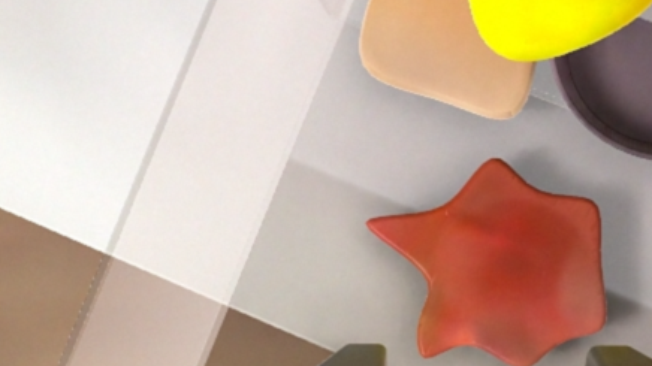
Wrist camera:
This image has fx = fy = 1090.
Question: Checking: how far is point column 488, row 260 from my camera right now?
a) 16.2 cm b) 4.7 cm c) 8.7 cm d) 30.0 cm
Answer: d

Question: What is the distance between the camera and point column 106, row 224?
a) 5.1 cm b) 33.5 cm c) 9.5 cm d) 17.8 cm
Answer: b

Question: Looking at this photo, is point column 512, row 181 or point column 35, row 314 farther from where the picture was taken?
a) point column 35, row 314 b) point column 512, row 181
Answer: a

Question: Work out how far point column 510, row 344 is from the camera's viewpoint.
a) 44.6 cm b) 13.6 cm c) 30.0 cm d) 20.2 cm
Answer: c

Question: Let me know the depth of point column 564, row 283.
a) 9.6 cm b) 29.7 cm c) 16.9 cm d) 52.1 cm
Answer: b

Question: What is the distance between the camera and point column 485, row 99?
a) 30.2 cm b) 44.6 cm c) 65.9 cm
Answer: a

